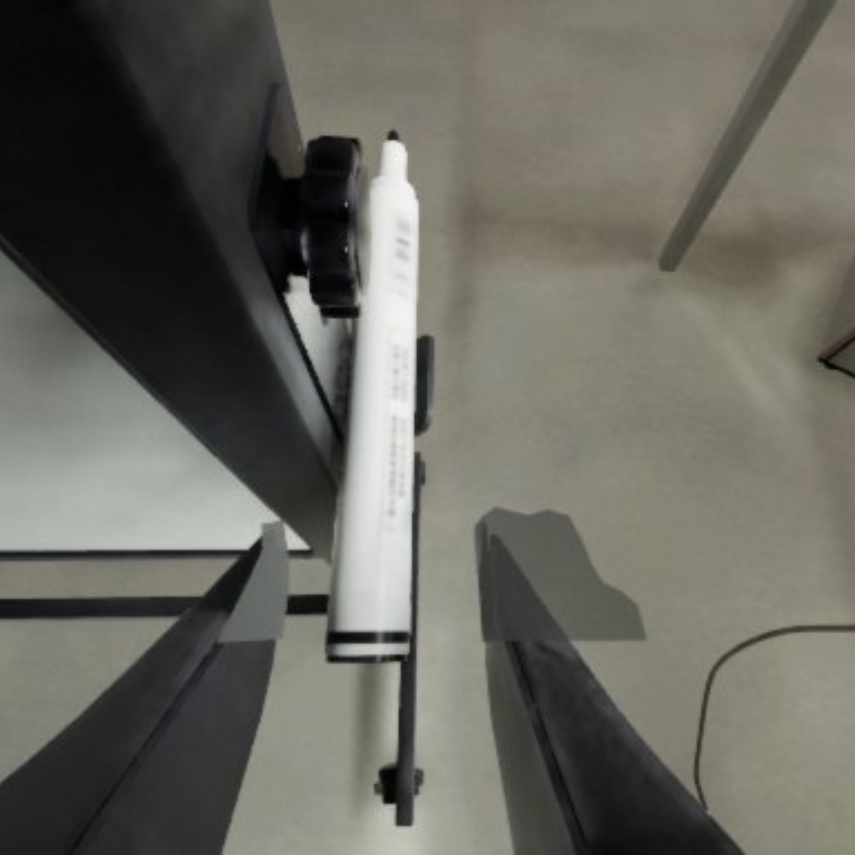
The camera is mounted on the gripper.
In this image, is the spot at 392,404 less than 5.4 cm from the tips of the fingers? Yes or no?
yes

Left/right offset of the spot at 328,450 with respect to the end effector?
1.2 cm to the left

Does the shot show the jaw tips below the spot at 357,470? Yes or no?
yes

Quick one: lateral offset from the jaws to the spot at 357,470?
0.5 cm to the left

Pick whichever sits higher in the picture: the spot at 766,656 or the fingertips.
the fingertips

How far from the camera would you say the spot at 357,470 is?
10.7 cm

